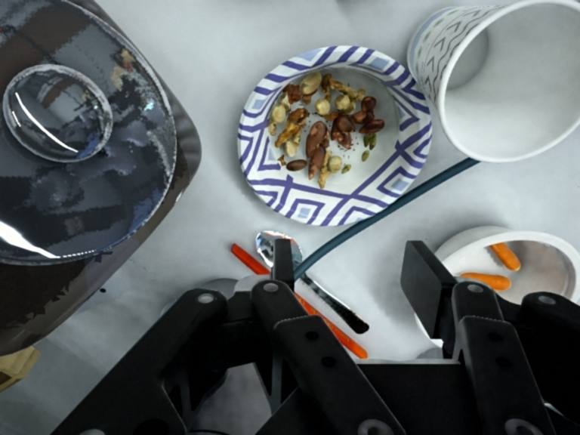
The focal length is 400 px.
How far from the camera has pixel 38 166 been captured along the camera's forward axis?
0.171 meters

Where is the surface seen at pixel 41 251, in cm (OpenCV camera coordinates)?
(-10.8, 1.5, 17.5)

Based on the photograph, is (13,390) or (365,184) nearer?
(365,184)

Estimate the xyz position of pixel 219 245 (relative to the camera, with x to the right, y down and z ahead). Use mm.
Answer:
(-72, 29, 412)

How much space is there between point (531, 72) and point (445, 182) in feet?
0.425

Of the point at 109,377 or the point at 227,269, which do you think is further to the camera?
the point at 227,269

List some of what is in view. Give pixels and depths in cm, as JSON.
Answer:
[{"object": "teal power cable", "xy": [453, 171], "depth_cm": 34.1}, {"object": "baby carrot", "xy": [504, 251], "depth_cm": 40.4}, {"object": "brown nut", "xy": [315, 140], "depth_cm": 33.7}, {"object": "metal spoon", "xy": [343, 313], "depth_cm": 45.7}]

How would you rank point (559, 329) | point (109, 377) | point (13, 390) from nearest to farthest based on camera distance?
1. point (109, 377)
2. point (559, 329)
3. point (13, 390)

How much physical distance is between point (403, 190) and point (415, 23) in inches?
5.07

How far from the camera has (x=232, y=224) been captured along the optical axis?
0.399 m

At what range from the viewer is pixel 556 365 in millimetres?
122

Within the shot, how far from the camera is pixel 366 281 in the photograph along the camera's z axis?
0.442 m

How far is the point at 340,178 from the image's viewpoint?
372mm

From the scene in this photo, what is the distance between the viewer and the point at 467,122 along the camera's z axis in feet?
0.914

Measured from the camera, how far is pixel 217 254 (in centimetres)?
41.8

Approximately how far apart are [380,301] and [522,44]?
0.946 ft

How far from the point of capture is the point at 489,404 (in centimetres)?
7.4

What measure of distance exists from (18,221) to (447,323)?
170 millimetres
